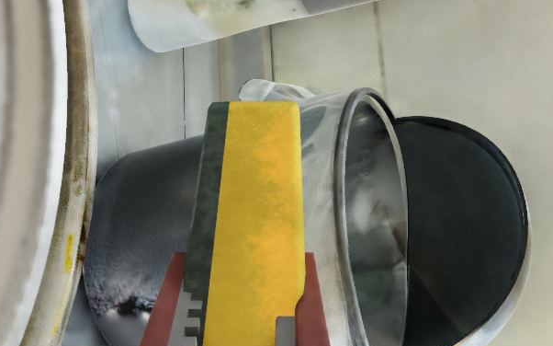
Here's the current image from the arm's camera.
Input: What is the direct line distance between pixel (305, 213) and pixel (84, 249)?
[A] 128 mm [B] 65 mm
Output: A
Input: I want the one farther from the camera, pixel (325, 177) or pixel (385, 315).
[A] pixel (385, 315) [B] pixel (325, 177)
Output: A
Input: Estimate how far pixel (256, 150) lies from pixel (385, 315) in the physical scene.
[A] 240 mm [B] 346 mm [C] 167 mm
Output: B
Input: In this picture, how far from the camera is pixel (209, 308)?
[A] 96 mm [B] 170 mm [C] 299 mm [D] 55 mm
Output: A
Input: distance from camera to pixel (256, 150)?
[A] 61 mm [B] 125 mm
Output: B
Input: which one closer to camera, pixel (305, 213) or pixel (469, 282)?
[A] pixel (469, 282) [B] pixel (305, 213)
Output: B
